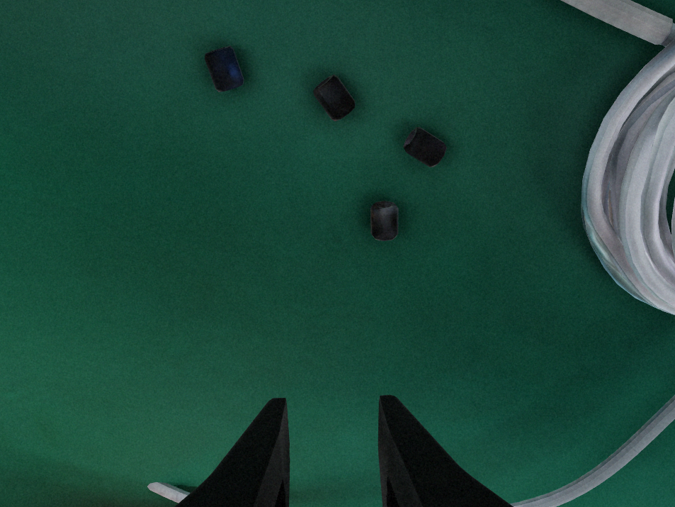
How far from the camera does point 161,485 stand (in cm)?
20.0

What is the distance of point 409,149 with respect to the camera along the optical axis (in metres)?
0.15

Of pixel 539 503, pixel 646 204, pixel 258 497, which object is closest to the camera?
pixel 258 497

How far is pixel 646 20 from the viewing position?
0.13m

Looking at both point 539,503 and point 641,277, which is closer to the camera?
point 641,277

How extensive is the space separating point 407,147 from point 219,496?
0.10m

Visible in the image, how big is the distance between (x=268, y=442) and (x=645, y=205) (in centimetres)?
9.9

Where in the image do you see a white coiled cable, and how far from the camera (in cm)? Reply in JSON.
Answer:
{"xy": [667, 279], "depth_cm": 14.5}

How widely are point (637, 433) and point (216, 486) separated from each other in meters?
0.14

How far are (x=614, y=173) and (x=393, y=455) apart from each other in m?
0.09

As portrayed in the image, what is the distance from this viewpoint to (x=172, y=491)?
0.653ft

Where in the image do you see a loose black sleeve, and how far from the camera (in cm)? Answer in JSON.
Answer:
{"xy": [387, 223], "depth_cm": 15.5}

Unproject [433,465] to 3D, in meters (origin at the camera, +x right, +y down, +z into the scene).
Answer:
(0.013, 0.029, 0.079)

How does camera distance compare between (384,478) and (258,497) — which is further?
(384,478)

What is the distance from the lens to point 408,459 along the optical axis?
8.2 cm

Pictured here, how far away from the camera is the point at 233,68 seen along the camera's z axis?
13.9cm

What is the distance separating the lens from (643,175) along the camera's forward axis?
0.13m

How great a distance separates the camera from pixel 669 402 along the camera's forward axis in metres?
0.17

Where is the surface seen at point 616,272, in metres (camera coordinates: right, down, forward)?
(0.076, 0.005, 0.160)
